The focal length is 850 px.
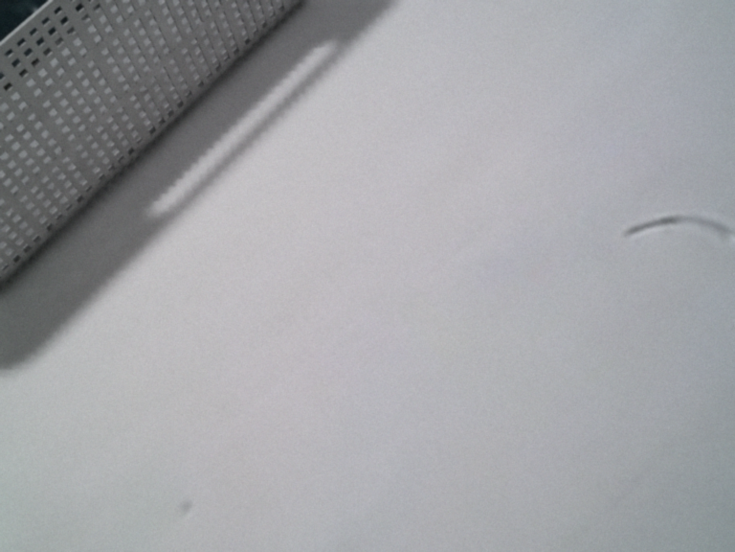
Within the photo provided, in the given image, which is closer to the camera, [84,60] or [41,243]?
[84,60]

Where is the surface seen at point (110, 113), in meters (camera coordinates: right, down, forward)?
(-0.107, -0.068, 0.355)

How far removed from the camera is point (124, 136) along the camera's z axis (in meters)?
0.369

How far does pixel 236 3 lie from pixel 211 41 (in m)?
0.020

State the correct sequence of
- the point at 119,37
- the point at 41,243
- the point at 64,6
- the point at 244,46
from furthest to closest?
1. the point at 244,46
2. the point at 41,243
3. the point at 119,37
4. the point at 64,6

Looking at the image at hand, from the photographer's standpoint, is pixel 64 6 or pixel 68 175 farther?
pixel 68 175

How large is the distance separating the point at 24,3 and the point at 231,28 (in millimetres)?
137

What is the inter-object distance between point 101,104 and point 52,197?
0.044m

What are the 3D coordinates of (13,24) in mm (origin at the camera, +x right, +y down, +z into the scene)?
(-181, -129, 437)

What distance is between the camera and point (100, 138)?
358mm

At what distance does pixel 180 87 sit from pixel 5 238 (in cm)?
9.8

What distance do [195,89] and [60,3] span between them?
8.4 centimetres

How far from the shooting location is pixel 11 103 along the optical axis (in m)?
0.317

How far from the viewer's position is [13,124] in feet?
1.059

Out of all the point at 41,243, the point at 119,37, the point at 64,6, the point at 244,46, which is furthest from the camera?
the point at 244,46

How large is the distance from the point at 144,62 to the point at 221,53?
0.136 feet

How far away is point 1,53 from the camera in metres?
0.303

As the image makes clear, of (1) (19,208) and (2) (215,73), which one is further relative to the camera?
(2) (215,73)

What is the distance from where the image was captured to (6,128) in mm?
321

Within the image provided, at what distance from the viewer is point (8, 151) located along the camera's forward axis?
0.328 m

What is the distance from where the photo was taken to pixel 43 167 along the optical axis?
1.130 feet

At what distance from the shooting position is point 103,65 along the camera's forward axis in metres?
0.340

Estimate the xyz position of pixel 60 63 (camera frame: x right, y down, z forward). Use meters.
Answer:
(-0.117, -0.081, 0.324)
